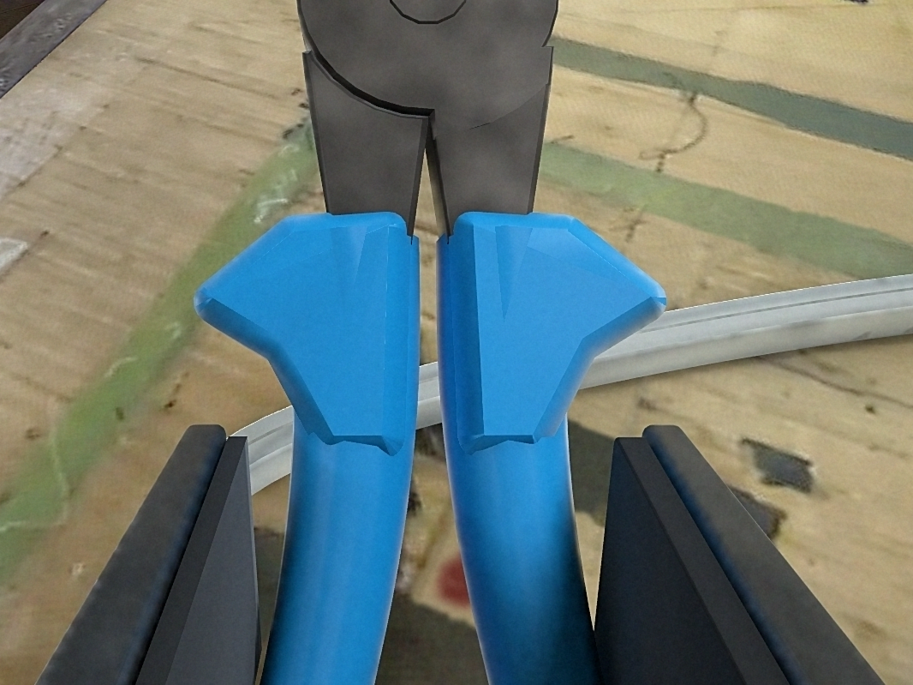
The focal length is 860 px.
fingertips to the blue handled pliers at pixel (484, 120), full move in tool frame pls
In cm, please. right by 0.6; up by 4.4; forward by 1.8
sideways and vertical correction to aim the gripper at pixel (544, 229) in cm? right by 1.2; up by 3.4
For alignment with pixel (802, 427), what lateral step should the arm take in cm? right by 9.0
From the jaws, how far left or right is pixel (851, 500) in cm? right by 9.5
Is pixel (851, 500) beyond where the jaws end up after a 6 centimetres advance along their pointing direction? yes
how far is pixel (544, 229) in front of gripper along the direction its pointing
In cm, please. Leave out the unit. 1.0
how far do the fingers have to go forward to get to pixel (802, 427)
In cm, please. Leave out the unit. 9.5
